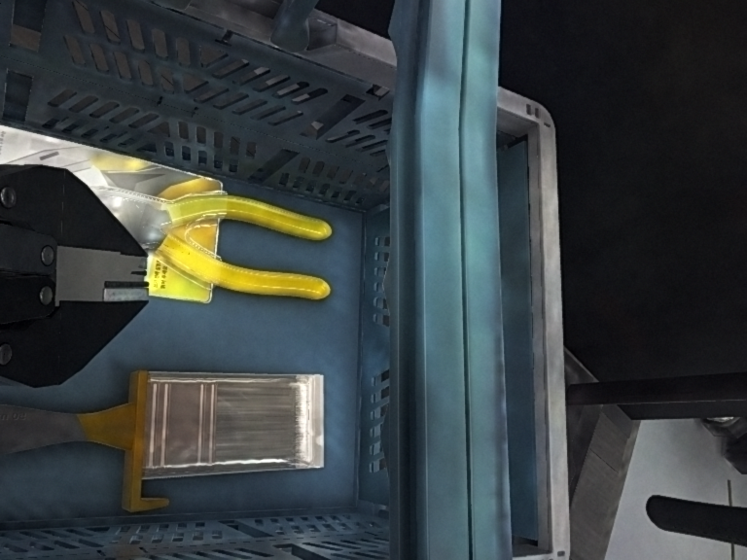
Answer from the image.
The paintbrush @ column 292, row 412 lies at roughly thirteen inches from the camera.
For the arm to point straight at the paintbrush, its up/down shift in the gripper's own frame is three inches down.
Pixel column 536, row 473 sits seven inches from the gripper's fingertips.
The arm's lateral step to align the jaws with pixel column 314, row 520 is one inch right.
